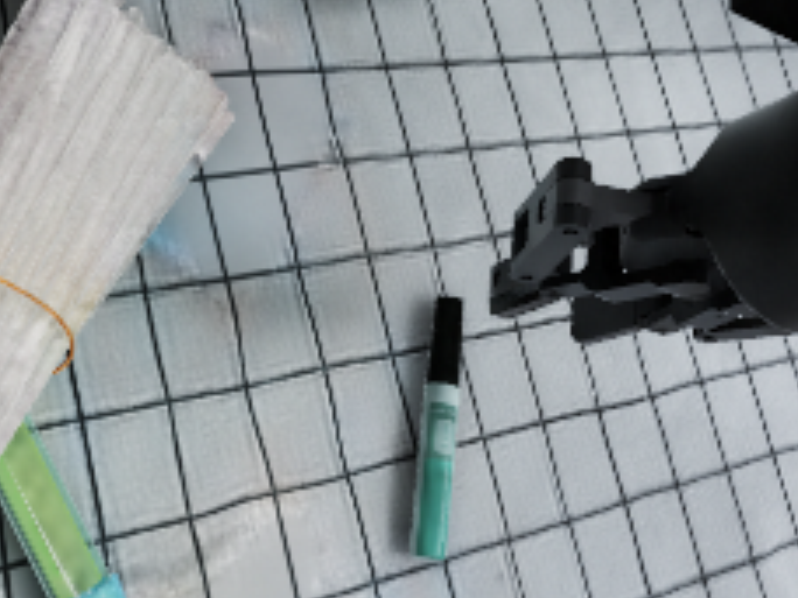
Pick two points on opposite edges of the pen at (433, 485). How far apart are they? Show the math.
True size: about 7.5 cm
Edges: (427, 559), (443, 384)
Size in the image = sqrt((443 - 427)^2 + (559 - 384)^2) = 176 px
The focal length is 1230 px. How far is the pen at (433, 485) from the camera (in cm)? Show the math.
Distance from the camera = focal length * true size / size in the image = 1230 * 7.5 / 176 = 52.4 cm
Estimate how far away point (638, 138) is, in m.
0.683
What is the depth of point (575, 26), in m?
0.685
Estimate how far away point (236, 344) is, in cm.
52.3
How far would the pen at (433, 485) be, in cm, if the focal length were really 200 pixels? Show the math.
Distance from the camera = focal length * true size / size in the image = 200 * 7.5 / 176 = 8.5 cm
